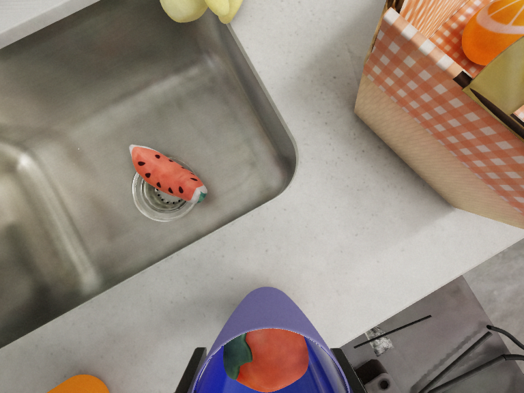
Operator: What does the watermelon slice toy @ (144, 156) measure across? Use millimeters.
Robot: 52 mm wide.
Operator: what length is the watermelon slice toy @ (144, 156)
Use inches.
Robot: 5.1 in, roughly.
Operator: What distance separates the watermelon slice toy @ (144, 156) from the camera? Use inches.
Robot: Its depth is about 11.0 in.
